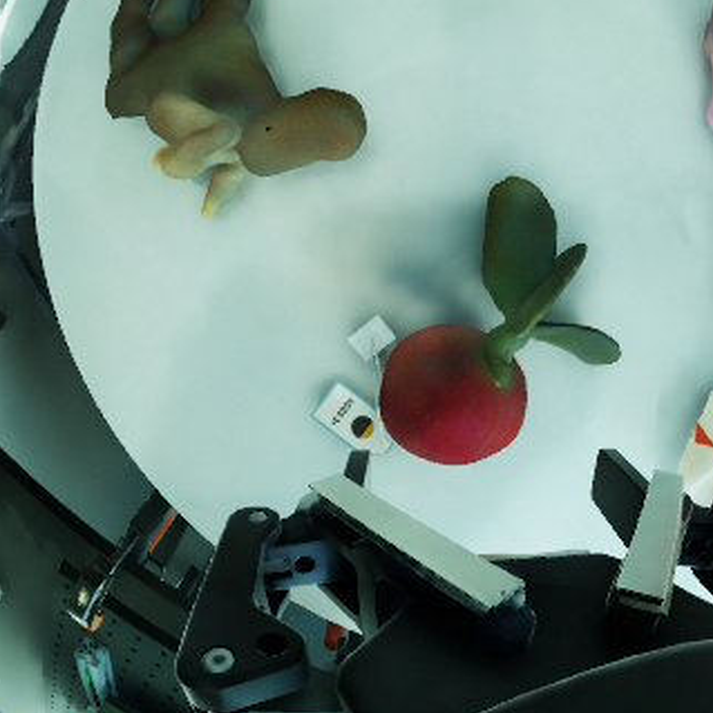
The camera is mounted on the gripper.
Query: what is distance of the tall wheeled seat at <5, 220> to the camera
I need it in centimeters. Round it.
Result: 93
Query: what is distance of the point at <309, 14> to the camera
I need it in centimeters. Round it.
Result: 23
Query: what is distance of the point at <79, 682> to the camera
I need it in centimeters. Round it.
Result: 33
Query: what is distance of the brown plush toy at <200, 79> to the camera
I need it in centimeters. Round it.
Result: 20
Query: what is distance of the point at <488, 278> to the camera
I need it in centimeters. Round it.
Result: 24
